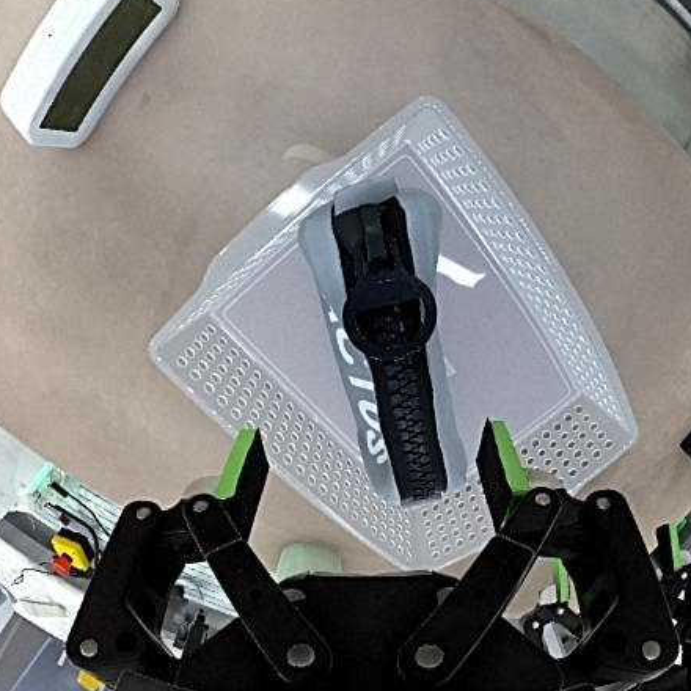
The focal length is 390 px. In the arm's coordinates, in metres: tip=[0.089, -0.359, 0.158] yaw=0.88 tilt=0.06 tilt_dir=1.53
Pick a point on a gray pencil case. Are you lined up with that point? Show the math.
Gray pencil case: at (404, 401)
Going straight down, the gripper lands at: (365, 345)
Offset right in the image: about 0.017 m
Offset up in the image: about -0.009 m
Image right, in the arm's axes = (cos(yaw), sin(yaw)) = (cos(0.88), sin(0.88)) = (0.637, 0.771)
Image up, in the arm's axes = (-sin(yaw), cos(yaw)) = (-0.771, 0.637)
Move = offset right * image right + offset up * image up = 0.017 * (0.637, 0.771) + (-0.009) * (-0.771, 0.637) = (0.018, 0.007) m
Goal = tip + move = (0.089, -0.359) + (0.018, 0.007) = (0.107, -0.352) m
Length of the move = sqrt(0.018^2 + 0.007^2) = 0.019 m
Lined up (within 0.02 m)? 0.019 < 0.02, so yes
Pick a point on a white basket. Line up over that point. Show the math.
White basket: at (523, 372)
Going straight down, the gripper lands at: (365, 345)
Offset right in the image: about 0.129 m
Offset up in the image: about -0.053 m
Image right, in the arm's axes = (cos(yaw), sin(yaw)) = (cos(0.88), sin(0.88)) = (0.637, 0.771)
Image up, in the arm's axes = (-sin(yaw), cos(yaw)) = (-0.771, 0.637)
Move = offset right * image right + offset up * image up = 0.129 * (0.637, 0.771) + (-0.053) * (-0.771, 0.637) = (0.123, 0.066) m
Goal = tip + move = (0.089, -0.359) + (0.123, 0.066) = (0.212, -0.293) m
Length of the move = sqrt(0.123^2 + 0.066^2) = 0.140 m
Lined up already (within 0.02 m)? 0.140 >= 0.02, so no
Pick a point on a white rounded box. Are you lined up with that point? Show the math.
White rounded box: at (71, 52)
Going straight down, the gripper lands at: (365, 345)
Offset right in the image: about -0.167 m
Offset up in the image: about 0.205 m
Image right, in the arm's axes = (cos(yaw), sin(yaw)) = (cos(0.88), sin(0.88)) = (0.637, 0.771)
Image up, in the arm's axes = (-sin(yaw), cos(yaw)) = (-0.771, 0.637)
Move = offset right * image right + offset up * image up = -0.167 * (0.637, 0.771) + 0.205 * (-0.771, 0.637) = (-0.264, 0.002) m
Goal = tip + move = (0.089, -0.359) + (-0.264, 0.002) = (-0.175, -0.357) m
Length of the move = sqrt((-0.264)^2 + 0.002^2) = 0.264 m
Lined up (within 0.02 m)? 0.264 >= 0.02, so no
